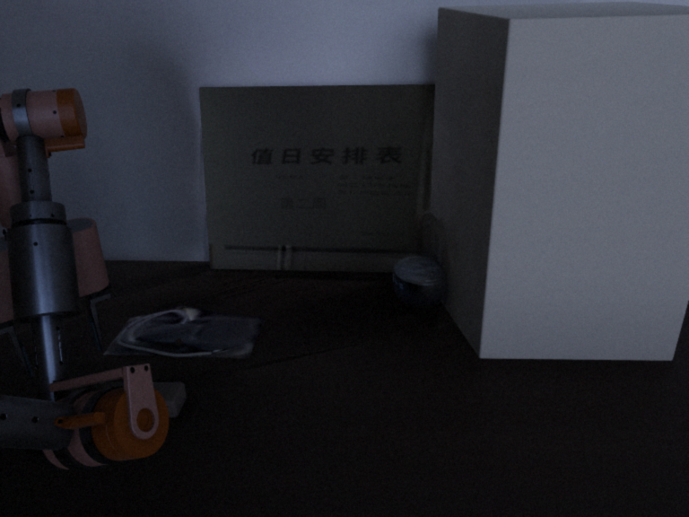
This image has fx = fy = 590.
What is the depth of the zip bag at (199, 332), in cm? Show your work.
Physical span ≈ 20.6 cm
Opposite edges: (122, 330), (258, 334)
Apparent span = √((258 − 122)² + (334 − 330)²) = 136 px
Depth = focal length × physical span ÷ apparent span = 590 × 20.6 ÷ 136 = 89.4 cm
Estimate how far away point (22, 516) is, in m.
0.57
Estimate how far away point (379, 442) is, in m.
0.65
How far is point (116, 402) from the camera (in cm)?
49.4
